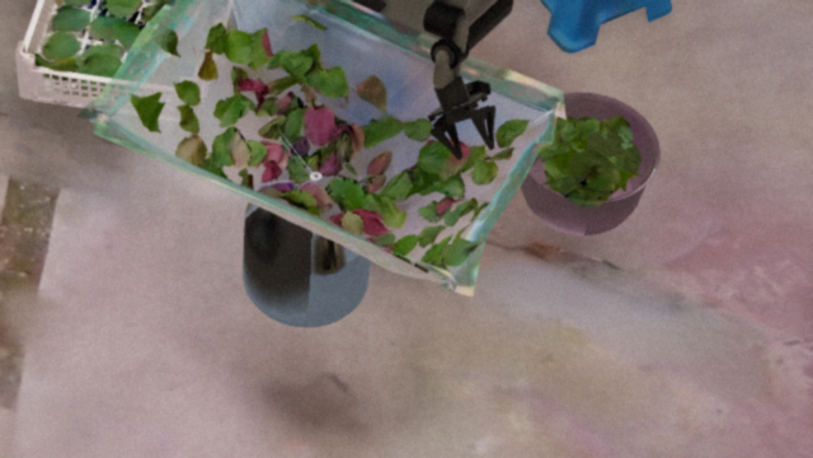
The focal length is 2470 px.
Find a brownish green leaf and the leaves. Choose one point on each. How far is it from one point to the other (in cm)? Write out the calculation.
Brownish green leaf: pixel (374, 84), depth ≈ 480.0 cm
Leaves: pixel (586, 163), depth ≈ 505.4 cm
Gap in the image plane ≈ 45.4 cm
Depth gap = 505.4 - 480.0 = 25.4 cm
Straight-line distance = √(gap in the image plane² + depth gap²) = √(45.4² + 25.4²) = 52.0 cm
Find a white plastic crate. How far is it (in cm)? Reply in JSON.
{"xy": [83, 97], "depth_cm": 496.6}
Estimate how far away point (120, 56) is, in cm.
503.8
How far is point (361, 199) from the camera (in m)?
4.762
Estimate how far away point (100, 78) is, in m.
4.911
